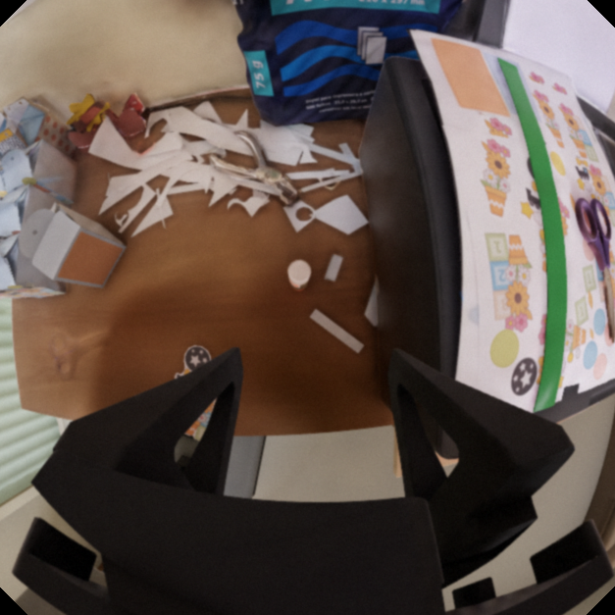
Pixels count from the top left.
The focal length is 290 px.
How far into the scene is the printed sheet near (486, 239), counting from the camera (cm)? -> 15 cm, roughly.
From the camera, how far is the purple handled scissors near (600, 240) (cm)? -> Looks like 15 cm.
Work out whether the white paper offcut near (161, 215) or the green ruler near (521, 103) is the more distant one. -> The white paper offcut sits farther back.
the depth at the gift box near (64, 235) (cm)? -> Depth: 20 cm.
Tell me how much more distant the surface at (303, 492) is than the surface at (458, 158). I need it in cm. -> It's 103 cm deeper.
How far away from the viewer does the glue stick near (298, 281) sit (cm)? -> The camera is 22 cm from the glue stick near (298, 281).
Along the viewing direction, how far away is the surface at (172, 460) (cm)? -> About 5 cm from the camera.
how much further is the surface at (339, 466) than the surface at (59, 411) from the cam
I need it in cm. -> 90 cm behind.
